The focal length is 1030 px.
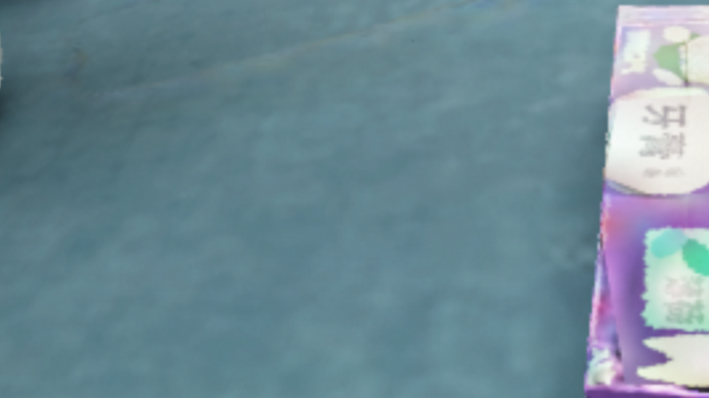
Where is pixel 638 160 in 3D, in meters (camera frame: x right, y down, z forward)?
(0.093, -0.012, 0.329)

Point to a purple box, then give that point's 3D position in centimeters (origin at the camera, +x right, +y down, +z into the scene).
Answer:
(673,187), at (10.0, -0.3, 31.6)

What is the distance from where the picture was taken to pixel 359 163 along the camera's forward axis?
1.413 feet

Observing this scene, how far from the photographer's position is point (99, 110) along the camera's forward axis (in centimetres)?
49.9

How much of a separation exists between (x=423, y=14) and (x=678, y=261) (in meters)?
0.24

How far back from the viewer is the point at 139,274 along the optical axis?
16.17 inches

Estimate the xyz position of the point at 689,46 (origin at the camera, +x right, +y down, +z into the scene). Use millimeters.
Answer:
(124, -56, 367)

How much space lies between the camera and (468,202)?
1.309 ft

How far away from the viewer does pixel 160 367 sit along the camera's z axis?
0.37 meters

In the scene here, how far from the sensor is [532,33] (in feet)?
1.55

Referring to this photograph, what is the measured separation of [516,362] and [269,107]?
18.7cm

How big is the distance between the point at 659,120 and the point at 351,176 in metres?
0.14

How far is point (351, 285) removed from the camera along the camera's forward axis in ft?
1.25

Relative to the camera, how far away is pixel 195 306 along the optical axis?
15.42 inches
